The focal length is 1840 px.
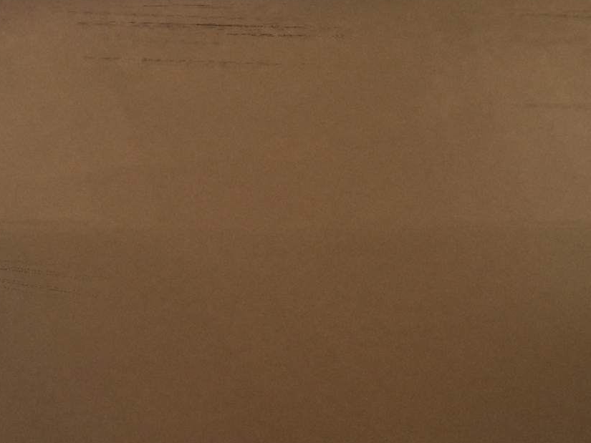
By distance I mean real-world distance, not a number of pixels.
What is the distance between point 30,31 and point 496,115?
0.088 metres

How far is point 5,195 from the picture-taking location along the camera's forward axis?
31.5 centimetres

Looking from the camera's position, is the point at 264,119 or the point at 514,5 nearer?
the point at 264,119

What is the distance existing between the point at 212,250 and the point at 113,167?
23mm

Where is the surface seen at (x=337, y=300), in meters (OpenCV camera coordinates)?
(0.007, 0.014, 0.324)

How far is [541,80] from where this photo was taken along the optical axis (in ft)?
1.105

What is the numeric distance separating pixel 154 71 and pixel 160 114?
0.45 inches

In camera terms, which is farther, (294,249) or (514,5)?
(514,5)

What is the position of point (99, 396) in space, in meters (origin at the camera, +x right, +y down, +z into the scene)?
(-0.036, 0.033, 0.343)

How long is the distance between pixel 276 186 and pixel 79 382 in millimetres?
56

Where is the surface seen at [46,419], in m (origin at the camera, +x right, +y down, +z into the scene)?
(-0.047, 0.038, 0.348)

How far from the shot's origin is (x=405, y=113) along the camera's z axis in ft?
1.084

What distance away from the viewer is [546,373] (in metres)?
0.339

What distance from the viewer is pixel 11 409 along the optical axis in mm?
345

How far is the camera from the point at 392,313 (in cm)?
32.7

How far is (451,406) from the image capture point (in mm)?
347

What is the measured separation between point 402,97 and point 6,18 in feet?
0.250

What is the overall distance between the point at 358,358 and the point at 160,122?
5.6 cm

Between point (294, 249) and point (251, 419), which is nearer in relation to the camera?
point (294, 249)

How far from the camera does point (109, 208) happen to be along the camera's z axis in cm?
31.3

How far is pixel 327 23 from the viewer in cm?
34.7
